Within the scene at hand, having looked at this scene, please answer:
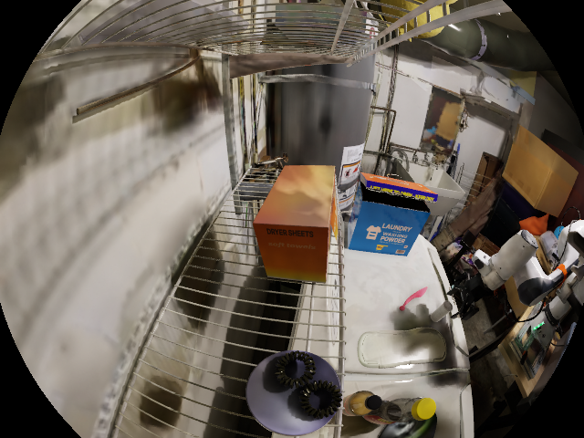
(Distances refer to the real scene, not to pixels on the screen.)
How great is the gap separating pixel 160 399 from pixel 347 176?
1.102 meters

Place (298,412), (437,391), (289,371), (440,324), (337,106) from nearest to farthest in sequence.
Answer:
1. (298,412)
2. (289,371)
3. (437,391)
4. (440,324)
5. (337,106)

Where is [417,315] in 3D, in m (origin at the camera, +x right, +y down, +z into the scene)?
(0.436, 0.334, 0.583)

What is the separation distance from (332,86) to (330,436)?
3.782 feet

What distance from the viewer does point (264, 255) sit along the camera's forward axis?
1.023 feet

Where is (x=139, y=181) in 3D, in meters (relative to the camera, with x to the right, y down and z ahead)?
(-0.226, -0.056, 0.249)

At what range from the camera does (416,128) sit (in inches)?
65.71

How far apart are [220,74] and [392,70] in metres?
1.730

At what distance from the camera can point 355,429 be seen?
0.317m

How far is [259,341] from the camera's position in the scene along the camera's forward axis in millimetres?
1229

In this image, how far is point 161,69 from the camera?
230mm

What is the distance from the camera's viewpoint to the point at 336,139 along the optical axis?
86.7cm

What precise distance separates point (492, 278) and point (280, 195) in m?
0.579

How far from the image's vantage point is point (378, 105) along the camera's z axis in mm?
1637

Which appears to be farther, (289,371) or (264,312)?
(264,312)

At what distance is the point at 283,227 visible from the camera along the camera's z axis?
0.266m

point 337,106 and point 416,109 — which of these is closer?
point 337,106
